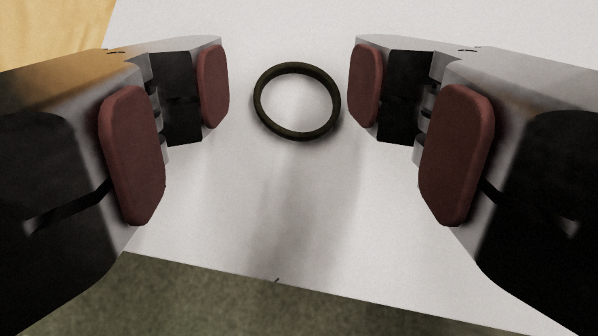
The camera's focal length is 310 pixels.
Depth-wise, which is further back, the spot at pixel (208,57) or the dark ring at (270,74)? dark ring at (270,74)
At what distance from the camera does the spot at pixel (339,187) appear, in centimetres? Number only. 16.8
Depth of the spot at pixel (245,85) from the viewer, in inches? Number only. 6.8
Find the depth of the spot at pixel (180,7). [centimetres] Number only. 17.9
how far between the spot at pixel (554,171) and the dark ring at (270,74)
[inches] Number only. 5.4
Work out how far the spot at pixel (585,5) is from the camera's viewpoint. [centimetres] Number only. 19.6
